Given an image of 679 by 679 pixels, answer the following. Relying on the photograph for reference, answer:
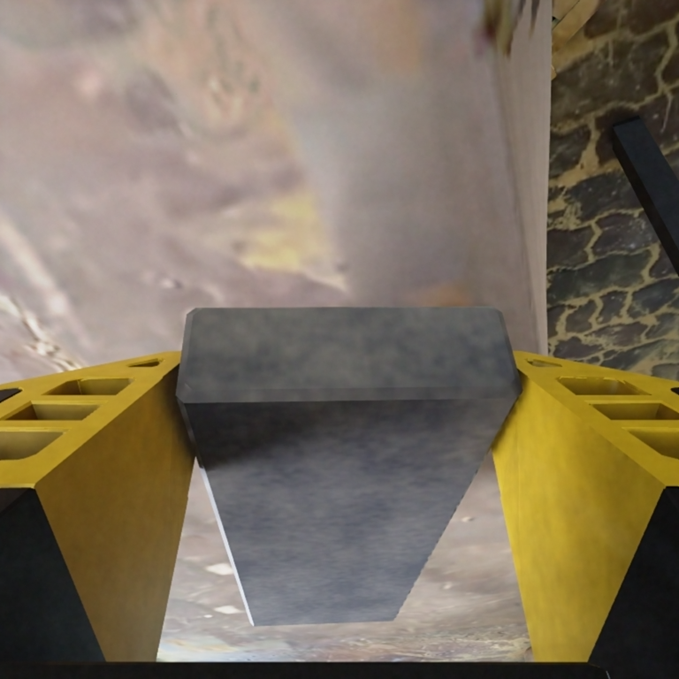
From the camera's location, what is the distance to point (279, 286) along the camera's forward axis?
0.162 meters

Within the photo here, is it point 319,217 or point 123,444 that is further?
point 319,217

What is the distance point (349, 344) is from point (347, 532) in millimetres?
67

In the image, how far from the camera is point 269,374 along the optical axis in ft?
0.324

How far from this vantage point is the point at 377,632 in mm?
480

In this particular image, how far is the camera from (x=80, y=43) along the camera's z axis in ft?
0.362

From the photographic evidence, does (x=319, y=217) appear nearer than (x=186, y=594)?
Yes

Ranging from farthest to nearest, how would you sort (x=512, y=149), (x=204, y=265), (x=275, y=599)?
(x=275, y=599)
(x=204, y=265)
(x=512, y=149)

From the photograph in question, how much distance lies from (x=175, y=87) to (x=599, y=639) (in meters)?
0.117

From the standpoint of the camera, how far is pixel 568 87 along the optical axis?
87.9cm

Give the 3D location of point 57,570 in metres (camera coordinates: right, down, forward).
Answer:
(-0.031, 0.026, 0.066)

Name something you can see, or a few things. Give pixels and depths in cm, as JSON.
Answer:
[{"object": "sharpening stone", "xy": [322, 461], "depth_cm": 11.6}]

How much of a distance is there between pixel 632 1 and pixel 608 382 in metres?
0.896

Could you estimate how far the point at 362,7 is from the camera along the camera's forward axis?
0.106m

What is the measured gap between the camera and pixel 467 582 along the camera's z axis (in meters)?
0.378

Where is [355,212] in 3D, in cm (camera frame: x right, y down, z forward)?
(0.4, -3.0, 14.2)

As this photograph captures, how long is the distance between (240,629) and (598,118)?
34.30 inches

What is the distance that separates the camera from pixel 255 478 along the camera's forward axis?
12.2 cm
